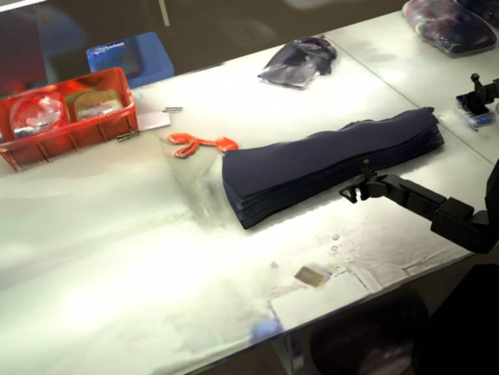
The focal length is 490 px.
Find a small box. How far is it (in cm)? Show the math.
Location: (483, 121)
Endpoints: (468, 123), (491, 117)
Size in the image = sqrt((491 - 468)**2 + (123 - 117)**2) = 24 px
True size ~ 10.1 cm
Depth = focal length * true size / size in the image = 490 * 10.1 / 24 = 206.2 cm
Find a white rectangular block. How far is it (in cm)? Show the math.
Location: (146, 122)
Endpoints: (137, 124), (169, 117)
Size in the image = sqrt((169 - 137)**2 + (124 - 117)**2) = 33 px
True size ~ 16.3 cm
Depth = focal length * true size / size in the image = 490 * 16.3 / 33 = 242.0 cm
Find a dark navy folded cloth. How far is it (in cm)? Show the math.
Location: (279, 158)
Endpoints: (225, 177), (434, 108)
Size in the image = sqrt((434 - 225)**2 + (177 - 108)**2) = 220 px
True size ~ 95.8 cm
Depth = focal length * true size / size in the image = 490 * 95.8 / 220 = 213.4 cm
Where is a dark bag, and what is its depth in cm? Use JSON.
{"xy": [447, 34], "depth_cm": 263.8}
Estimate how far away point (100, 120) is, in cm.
230.0
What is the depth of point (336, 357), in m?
2.182
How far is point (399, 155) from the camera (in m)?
2.004
